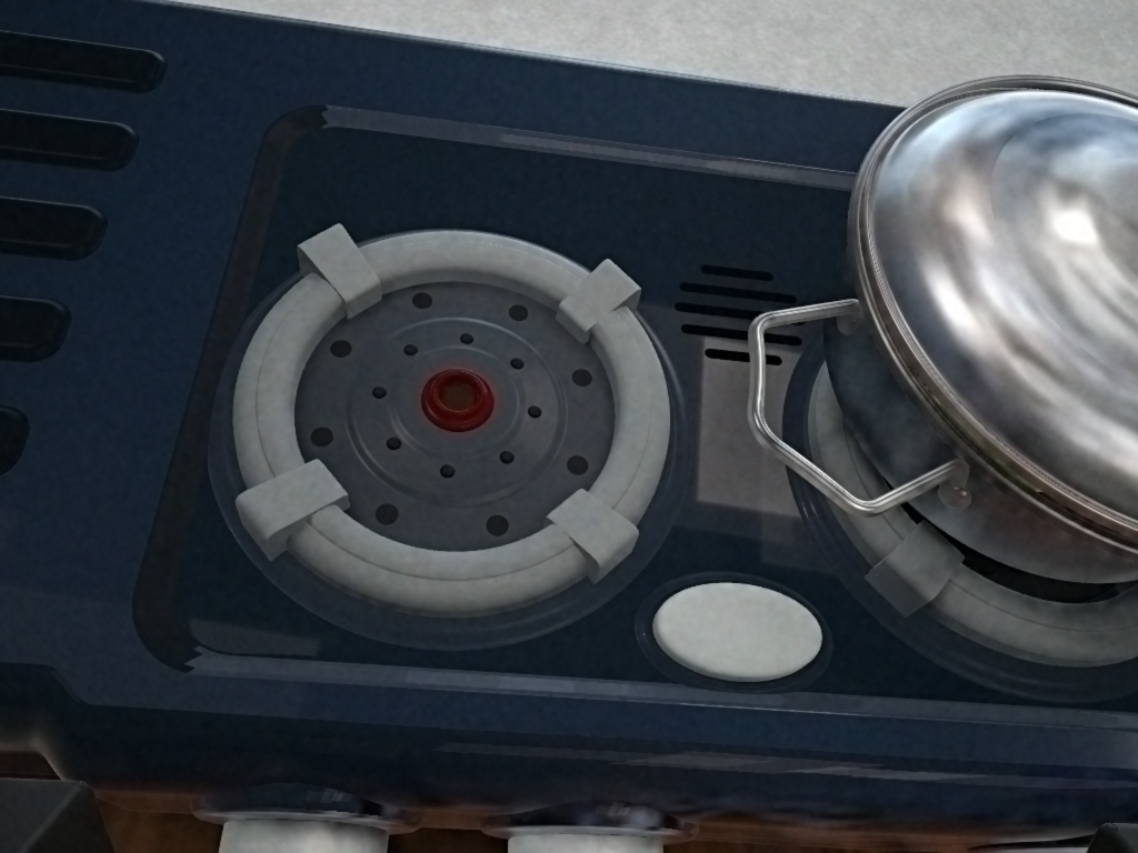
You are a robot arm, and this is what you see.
Q1. Give your best guess for how wide the white oval disc is. Tell me briefly.
A1. Something like 17 mm.

Q2. Whats the length of the white oval disc
Tell me briefly.
A2. Roughly 29 mm.

